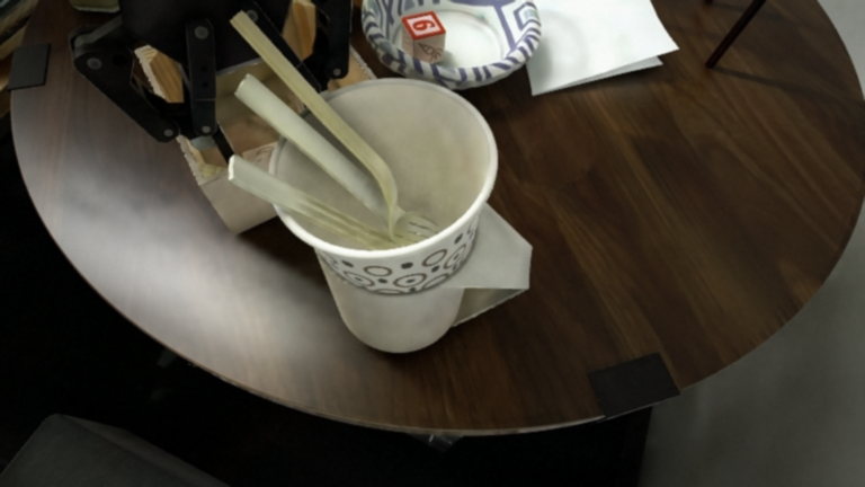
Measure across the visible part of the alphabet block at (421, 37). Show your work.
Actual size ≈ 3.8 cm
Edges: (402, 37), (445, 37)
Size in pixels = 445 - 402 = 43 px
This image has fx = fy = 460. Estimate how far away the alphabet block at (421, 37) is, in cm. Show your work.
Distance = focal length * actual size / size in pixels = 460 * 3.8 / 43 = 40.7 cm
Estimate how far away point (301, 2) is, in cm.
34.8
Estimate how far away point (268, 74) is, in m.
0.387
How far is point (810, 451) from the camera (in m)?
0.652
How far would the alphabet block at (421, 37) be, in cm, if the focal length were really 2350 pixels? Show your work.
Distance = focal length * actual size / size in pixels = 2350 * 3.8 / 43 = 207.7 cm
